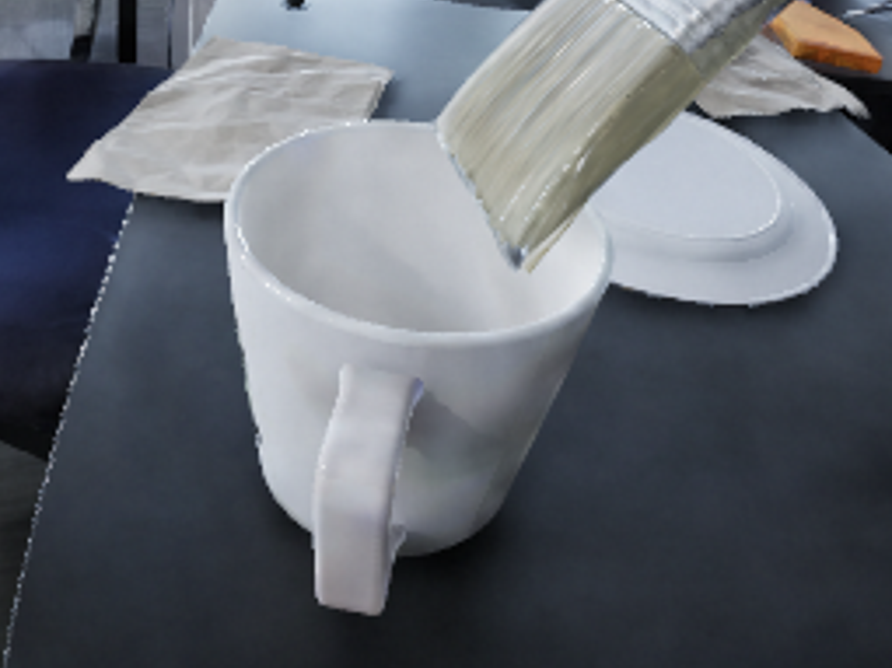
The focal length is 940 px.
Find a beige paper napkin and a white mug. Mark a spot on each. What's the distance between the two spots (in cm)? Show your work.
Beige paper napkin: pixel (229, 85), depth ≈ 42.2 cm
White mug: pixel (383, 372), depth ≈ 19.1 cm
Gap in the image plane ≈ 19.0 cm
Depth gap = 42.2 - 19.1 = 23.1 cm
Total distance = √(gap in the image plane² + depth gap²) = √(19.0² + 23.1²) = 29.9 cm
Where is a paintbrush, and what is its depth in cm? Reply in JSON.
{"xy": [627, 75], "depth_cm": 16.8}
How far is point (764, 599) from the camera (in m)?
0.27
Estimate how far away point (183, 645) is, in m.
0.21
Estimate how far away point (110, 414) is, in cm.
26.3
